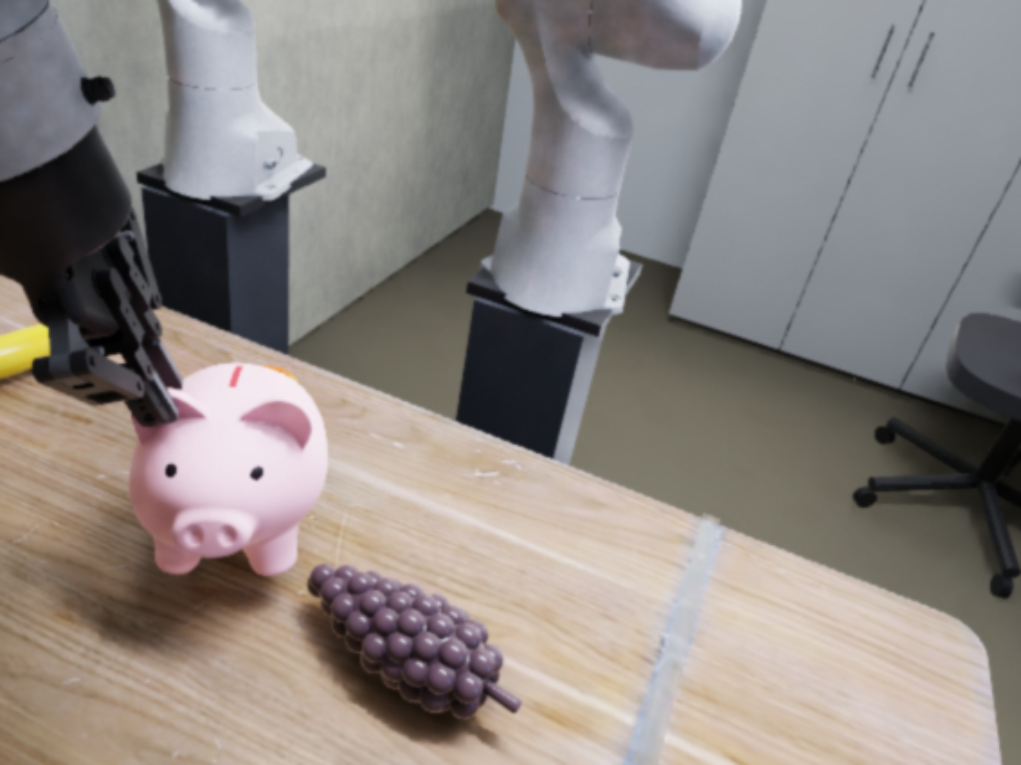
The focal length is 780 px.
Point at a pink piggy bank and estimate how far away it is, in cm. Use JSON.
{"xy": [231, 456], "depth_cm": 45.1}
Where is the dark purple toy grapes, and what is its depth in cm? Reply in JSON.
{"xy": [434, 668], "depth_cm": 45.2}
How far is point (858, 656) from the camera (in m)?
0.571
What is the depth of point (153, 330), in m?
0.434
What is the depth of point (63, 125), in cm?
31.2
